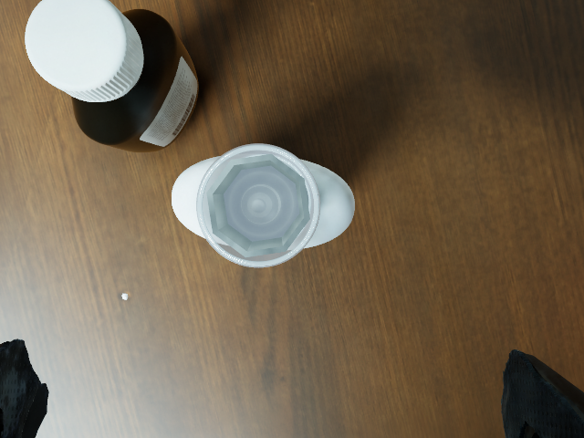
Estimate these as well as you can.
Estimate the distance from the camera to pixel (391, 94). Use centimetres.
26.3 cm
Along the viewing direction, how far away is pixel (290, 372), in centimetres?
26.9 cm
How far apart are pixel (391, 94) and pixel (568, 182) in real space, point to point, in centimetres?
10.3 cm
Give me the range from the camera to pixel (307, 148). Use centimetres.
26.3 cm
Give the depth of pixel (568, 182) relative to the camera. Use centimetres.
26.8 cm
From pixel (572, 216), how far is pixel (290, 372), in centimetres?
16.8 cm
Find the depth of pixel (484, 249). Use centimetres.
26.9 cm
